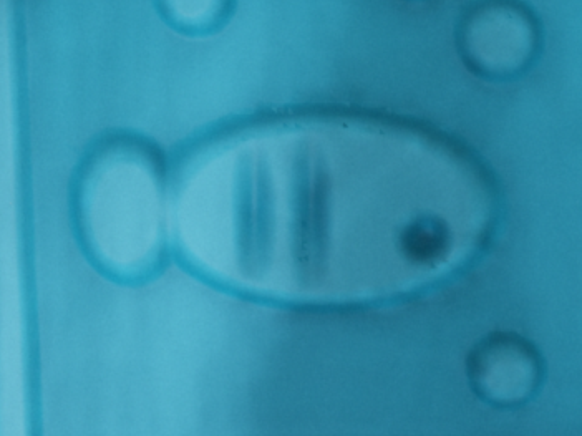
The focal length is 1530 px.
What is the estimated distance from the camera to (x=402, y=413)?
0.396 feet

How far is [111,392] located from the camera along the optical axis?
121 mm

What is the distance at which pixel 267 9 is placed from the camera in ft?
0.375

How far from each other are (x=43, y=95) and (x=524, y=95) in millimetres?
36

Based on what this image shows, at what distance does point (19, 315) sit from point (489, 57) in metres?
0.041

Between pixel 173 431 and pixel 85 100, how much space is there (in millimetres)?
27

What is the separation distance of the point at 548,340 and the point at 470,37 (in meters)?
0.025

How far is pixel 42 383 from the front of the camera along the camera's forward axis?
121 millimetres

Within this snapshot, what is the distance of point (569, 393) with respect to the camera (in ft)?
0.394

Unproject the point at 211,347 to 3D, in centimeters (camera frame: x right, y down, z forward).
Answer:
(-0.6, 1.0, 12.0)

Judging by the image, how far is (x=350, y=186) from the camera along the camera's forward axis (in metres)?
0.115

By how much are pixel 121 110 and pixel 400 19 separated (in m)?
0.022

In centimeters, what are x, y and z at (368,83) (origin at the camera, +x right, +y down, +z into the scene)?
(0.6, -1.0, 11.5)

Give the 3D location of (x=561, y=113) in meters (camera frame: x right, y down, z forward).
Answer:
(0.020, -0.008, 0.116)

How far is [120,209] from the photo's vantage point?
0.381ft

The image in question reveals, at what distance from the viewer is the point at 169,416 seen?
4.76 inches

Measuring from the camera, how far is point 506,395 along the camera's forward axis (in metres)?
0.119
